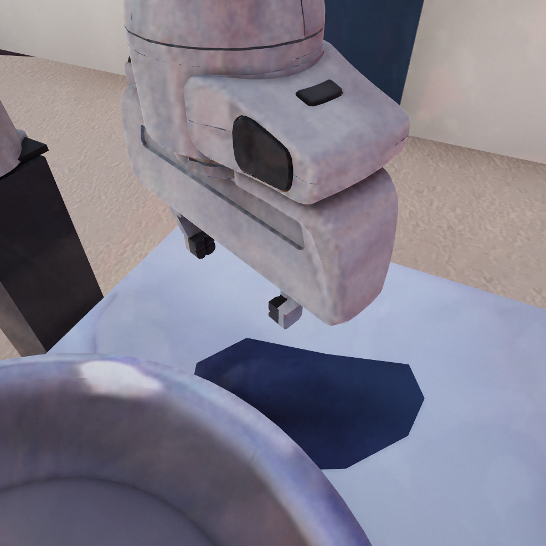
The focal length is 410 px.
Operator: Would the spot at (323,300) be more than 0.09 metres from the camera in this shot? Answer yes or no.
Robot: yes
Operator: At what distance from the camera does the spot at (396,101) appear?
Robot: About 1.892 metres.
Operator: Let me know the depth of the spot at (93,368).
Robot: Its depth is about 0.272 metres.
Operator: I'm wondering how far the spot at (323,300) is from the spot at (394,231).
Robot: It comes to 0.047 metres.
Operator: From this vantage point, how far off is the spot at (164,9)?
Robot: Around 0.151 metres.
Operator: how far away is the spot at (71,261) from the camera in this shot
Robot: About 0.709 metres from the camera.
